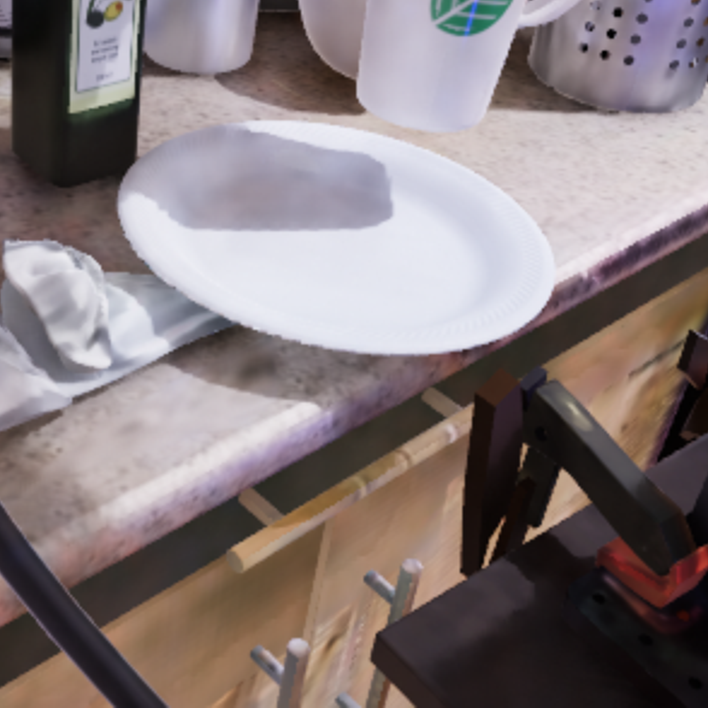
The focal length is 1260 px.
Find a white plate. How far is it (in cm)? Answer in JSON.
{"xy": [282, 189], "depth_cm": 69.2}
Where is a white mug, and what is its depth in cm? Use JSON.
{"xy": [461, 6], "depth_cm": 59.7}
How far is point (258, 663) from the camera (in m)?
0.697
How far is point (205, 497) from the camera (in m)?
0.520
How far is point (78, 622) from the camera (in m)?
0.136
